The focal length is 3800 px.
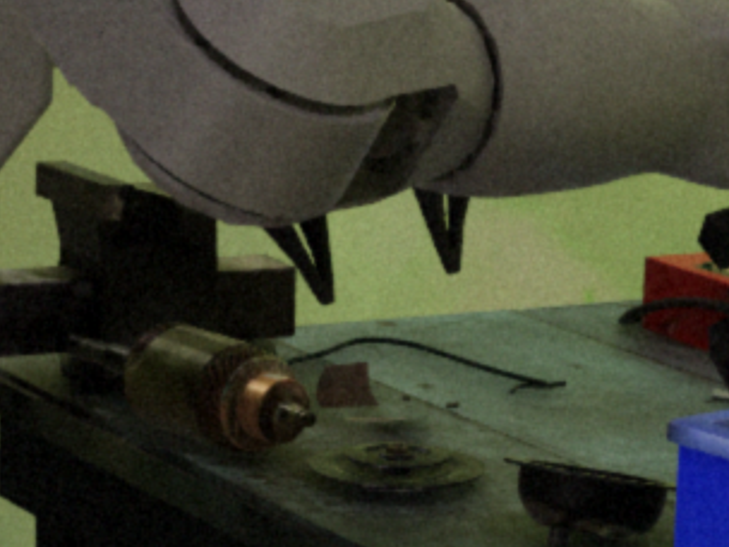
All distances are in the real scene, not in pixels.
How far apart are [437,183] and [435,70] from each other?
90 mm

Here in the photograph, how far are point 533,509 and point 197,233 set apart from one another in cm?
47.2

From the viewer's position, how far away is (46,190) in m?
2.644

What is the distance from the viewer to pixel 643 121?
5.945ft

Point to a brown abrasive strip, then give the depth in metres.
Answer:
[356, 375], 2.624 metres

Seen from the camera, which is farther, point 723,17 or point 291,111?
point 723,17

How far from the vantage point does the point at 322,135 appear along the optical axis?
1642 mm

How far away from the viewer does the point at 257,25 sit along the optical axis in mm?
1634

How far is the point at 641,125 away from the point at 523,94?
0.088 m

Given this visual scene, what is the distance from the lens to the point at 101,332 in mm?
2590

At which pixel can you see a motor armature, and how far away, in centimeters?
(214, 368), 242.5 centimeters

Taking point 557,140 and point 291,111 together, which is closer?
point 291,111

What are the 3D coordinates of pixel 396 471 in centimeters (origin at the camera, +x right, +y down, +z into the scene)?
(2.0, 12.3, 236.2)

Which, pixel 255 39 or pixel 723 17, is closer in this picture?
pixel 255 39

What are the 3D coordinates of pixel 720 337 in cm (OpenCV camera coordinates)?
(19.1, 3.4, 204.3)

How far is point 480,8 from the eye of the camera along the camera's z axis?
1.752 meters

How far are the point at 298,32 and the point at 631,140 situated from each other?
240mm

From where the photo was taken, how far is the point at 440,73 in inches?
66.92

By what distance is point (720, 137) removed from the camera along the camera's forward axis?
187.1cm

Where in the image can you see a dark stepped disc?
[404,461]
